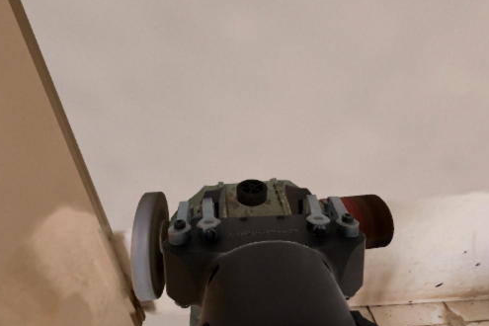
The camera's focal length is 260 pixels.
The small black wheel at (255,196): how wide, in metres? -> 0.04 metres.
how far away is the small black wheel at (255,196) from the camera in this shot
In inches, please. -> 12 inches.
